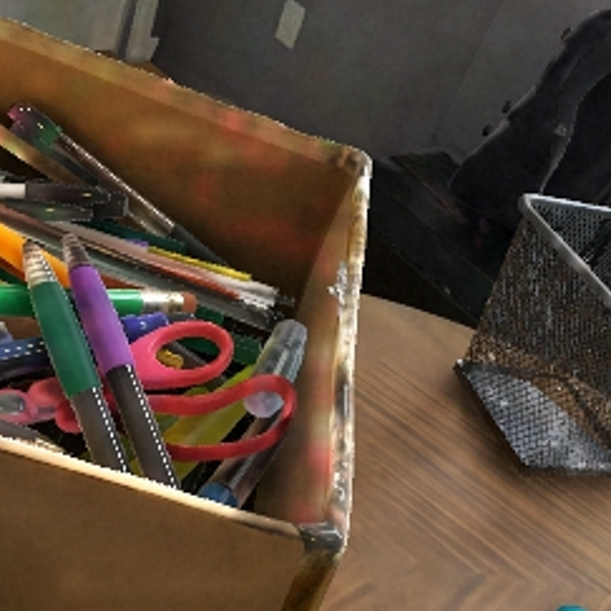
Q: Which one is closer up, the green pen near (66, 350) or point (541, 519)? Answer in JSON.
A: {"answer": "green pen near (66, 350)"}
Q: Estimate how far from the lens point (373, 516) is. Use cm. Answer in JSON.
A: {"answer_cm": 33}
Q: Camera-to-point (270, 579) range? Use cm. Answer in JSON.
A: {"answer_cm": 17}
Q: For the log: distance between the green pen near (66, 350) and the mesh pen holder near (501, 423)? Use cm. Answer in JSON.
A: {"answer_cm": 22}
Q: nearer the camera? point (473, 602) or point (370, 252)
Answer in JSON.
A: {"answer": "point (473, 602)"}
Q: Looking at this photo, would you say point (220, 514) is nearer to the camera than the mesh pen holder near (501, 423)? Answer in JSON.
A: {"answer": true}
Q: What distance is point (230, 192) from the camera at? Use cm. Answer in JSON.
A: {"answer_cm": 34}
